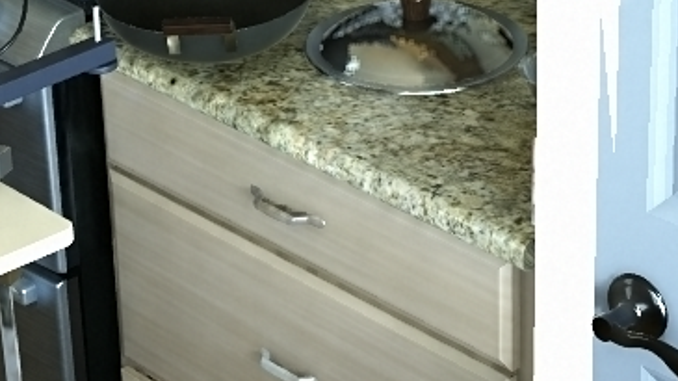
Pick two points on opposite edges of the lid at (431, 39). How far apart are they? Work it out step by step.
True size ≈ 26.8 cm
Opposite edges: (306, 39), (528, 39)
Size in the image = 528 - 306 = 222 px
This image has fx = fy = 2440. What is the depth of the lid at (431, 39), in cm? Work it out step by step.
Distance from the camera = focal length × true size / size in the image = 2440 × 26.8 / 222 = 294.6 cm
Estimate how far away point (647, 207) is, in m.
2.321
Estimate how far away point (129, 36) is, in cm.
288.3
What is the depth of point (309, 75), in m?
2.875
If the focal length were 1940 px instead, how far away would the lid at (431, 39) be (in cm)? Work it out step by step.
Distance from the camera = focal length × true size / size in the image = 1940 × 26.8 / 222 = 234.2 cm
